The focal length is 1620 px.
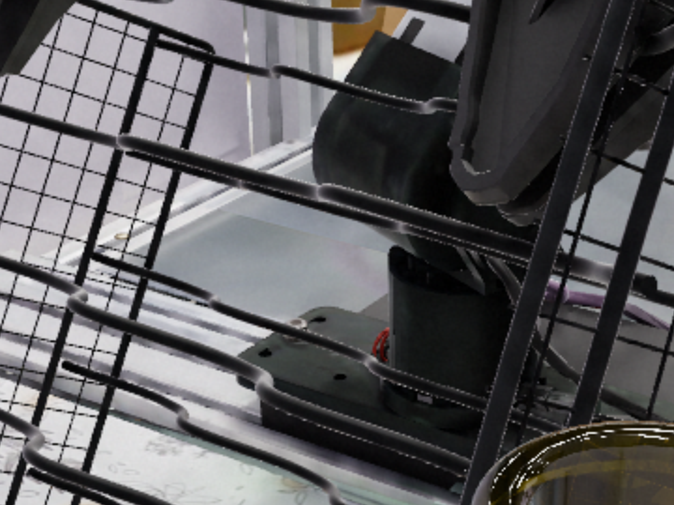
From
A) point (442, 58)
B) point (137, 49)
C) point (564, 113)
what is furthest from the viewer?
point (137, 49)

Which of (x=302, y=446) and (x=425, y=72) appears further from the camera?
(x=302, y=446)

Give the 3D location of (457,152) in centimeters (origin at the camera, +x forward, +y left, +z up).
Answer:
(29.4, -2.2, 1.8)

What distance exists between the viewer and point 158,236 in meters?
0.617

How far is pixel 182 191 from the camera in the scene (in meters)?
0.971

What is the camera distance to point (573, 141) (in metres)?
0.232

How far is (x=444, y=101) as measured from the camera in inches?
17.86

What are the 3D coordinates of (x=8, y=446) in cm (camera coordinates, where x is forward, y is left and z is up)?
(70.9, 14.0, -8.3)

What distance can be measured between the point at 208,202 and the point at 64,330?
363 millimetres

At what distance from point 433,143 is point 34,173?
1.271 feet

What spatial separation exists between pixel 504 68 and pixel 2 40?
0.263m

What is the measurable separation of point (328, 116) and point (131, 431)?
177 millimetres

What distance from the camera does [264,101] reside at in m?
1.055

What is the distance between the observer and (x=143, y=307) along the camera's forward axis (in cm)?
84.2

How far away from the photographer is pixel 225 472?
68.3cm

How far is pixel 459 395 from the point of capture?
1.460 ft

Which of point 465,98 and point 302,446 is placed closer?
point 465,98

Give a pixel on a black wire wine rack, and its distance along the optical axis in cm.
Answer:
(555, 217), 23.1 cm
